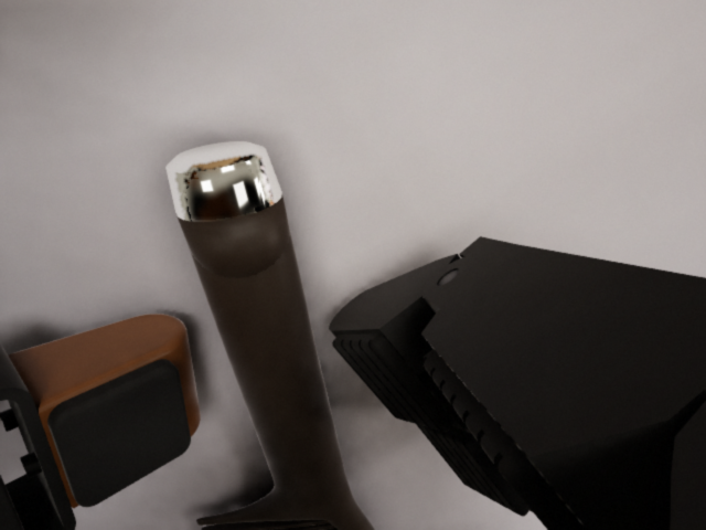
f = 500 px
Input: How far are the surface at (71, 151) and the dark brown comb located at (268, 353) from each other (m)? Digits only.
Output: 0.052
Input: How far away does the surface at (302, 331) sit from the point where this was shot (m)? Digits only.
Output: 0.104
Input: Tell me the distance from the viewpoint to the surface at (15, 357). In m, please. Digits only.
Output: 0.089
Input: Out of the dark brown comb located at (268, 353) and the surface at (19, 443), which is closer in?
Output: dark brown comb located at (268, 353)
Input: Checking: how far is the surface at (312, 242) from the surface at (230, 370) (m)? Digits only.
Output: 0.040
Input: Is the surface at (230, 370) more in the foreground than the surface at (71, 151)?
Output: no
